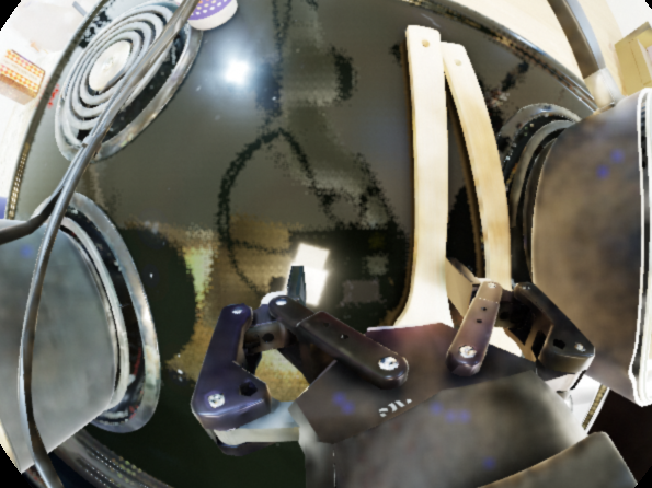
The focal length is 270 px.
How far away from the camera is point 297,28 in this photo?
161 millimetres

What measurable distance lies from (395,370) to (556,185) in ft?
0.478

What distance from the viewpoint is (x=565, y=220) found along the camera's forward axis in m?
0.106

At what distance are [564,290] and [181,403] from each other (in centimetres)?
26.9

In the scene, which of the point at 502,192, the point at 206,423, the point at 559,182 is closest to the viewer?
the point at 206,423

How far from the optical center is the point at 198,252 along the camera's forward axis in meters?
0.162

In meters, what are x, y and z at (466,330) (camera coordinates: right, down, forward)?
(0.047, 0.030, 0.080)

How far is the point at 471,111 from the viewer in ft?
0.500

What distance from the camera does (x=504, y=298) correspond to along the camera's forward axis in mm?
110

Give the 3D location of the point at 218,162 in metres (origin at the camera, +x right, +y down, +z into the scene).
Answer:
(-0.071, -0.053, 0.162)

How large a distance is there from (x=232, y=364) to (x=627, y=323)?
0.541 feet

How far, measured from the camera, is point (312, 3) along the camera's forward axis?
0.161m

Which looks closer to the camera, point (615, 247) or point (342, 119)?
point (615, 247)

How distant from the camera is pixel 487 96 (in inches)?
6.38

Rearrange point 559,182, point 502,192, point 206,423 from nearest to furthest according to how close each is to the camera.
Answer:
point 206,423
point 559,182
point 502,192

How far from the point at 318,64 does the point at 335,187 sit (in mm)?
94

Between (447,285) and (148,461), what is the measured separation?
0.314 meters

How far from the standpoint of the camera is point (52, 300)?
98 millimetres

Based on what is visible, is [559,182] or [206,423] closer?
[206,423]

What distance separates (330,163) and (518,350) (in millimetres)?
193

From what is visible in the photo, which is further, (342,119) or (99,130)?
(342,119)

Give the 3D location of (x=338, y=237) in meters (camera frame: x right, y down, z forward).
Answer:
(0.007, -0.004, 0.163)

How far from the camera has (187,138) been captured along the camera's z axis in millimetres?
162
